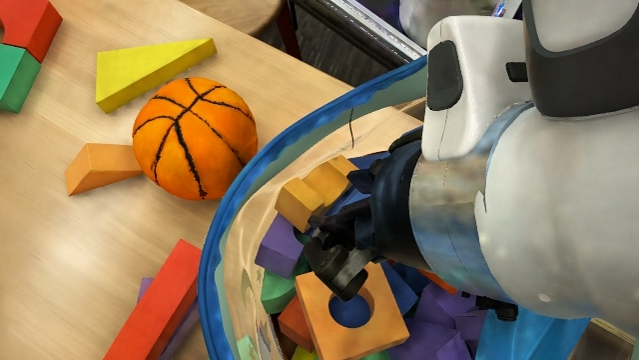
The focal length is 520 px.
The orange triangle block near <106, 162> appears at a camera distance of 59.6 cm.
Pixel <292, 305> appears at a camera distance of 48.1 cm.
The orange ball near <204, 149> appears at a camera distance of 53.1 cm.
